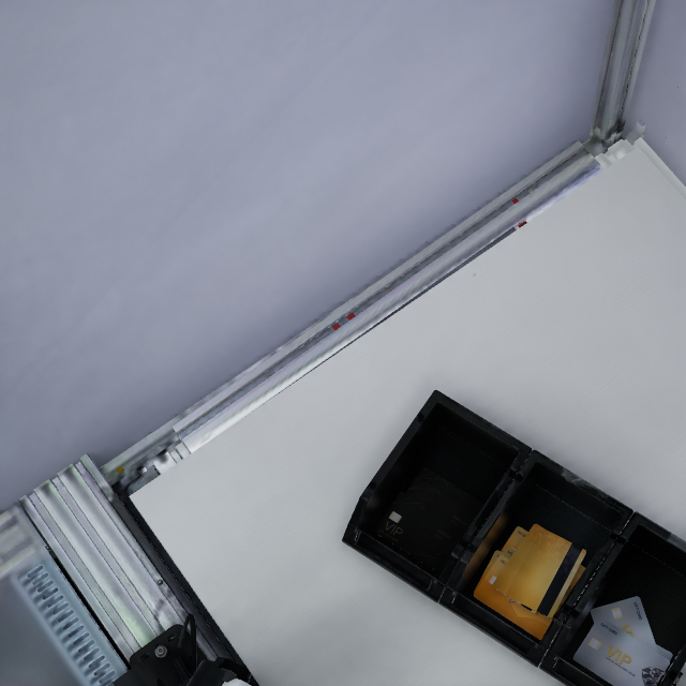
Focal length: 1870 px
Depth to the silver card near <617, 666>, please. (Unit: meters) Reply in plain English.
Answer: It's roughly 1.91 m from the lens.
Depth reading at the yellow card near <536, 628>, in meters? Reply in plain English.
Answer: I'd estimate 1.93 m.
Say the depth of the gold card near <542, 591>. (Unit: meters) Reply in plain English.
Answer: Approximately 1.94 m.
Based on this photo, what's the distance between the gold card near <542, 591> and the dark card near <461, 517>, in meters? Reply in plain English.
Answer: About 0.12 m apart.
Could you estimate how far the black card near <420, 540> is from the camera, in meters? Reply in plain English.
Answer: The black card near <420, 540> sits about 1.97 m away.
Estimate depth: the black compartment box near <540, 494>. (Unit: meters) Reply in plain English.
Answer: About 1.99 m.
distance from camera to the dark card near <461, 517>, in meters? Reply in plain English.
Answer: Its depth is about 1.98 m.
Please tell me the depth of the black bin near <462, 447> as seen from the camera. (Unit: meters) Reply in plain English.
Answer: 2.01 m, roughly.
